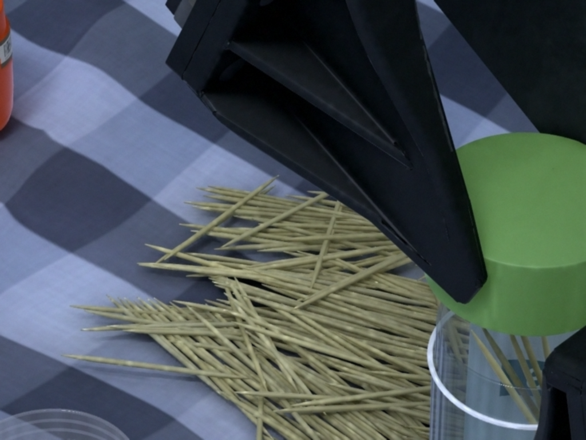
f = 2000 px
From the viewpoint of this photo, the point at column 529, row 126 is 76.1 centimeters away.
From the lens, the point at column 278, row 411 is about 63.6 centimeters away.
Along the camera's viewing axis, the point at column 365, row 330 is 67.0 centimeters out.
